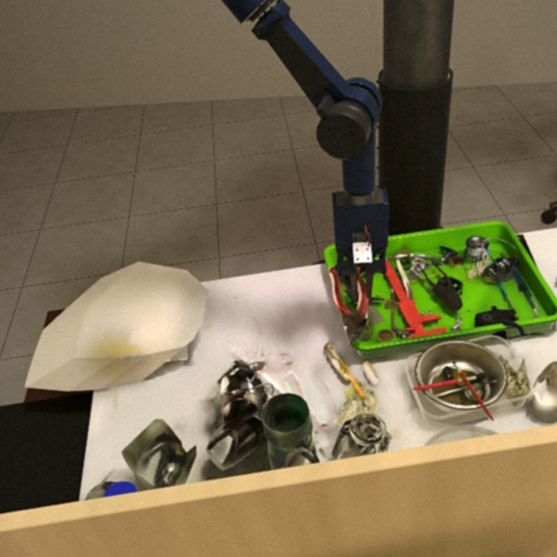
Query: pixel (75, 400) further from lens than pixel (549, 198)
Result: No
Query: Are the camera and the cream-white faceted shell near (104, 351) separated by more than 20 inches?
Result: Yes
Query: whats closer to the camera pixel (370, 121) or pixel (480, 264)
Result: Pixel (370, 121)
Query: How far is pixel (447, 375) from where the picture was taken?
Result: Roughly 38.0 inches
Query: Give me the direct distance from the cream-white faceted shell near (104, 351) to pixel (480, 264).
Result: Roughly 27.7 inches
